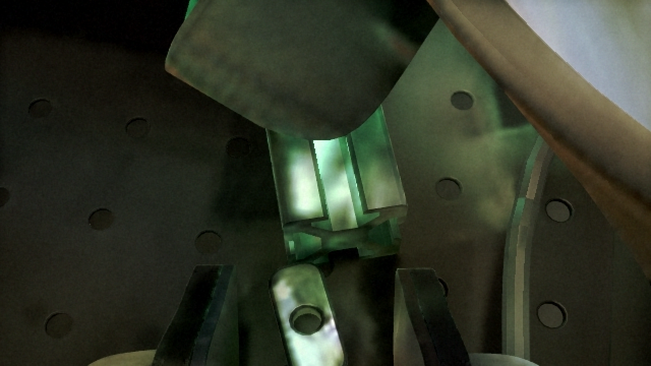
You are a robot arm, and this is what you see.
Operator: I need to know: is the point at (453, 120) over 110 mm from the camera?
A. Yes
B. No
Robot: A. Yes
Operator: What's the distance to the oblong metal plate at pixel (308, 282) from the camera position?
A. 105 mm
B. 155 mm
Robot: B. 155 mm
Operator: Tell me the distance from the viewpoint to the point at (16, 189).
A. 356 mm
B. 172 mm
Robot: B. 172 mm
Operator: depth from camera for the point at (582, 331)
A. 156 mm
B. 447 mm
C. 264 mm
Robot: A. 156 mm
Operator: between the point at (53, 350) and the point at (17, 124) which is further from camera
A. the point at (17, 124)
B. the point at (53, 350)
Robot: A. the point at (17, 124)
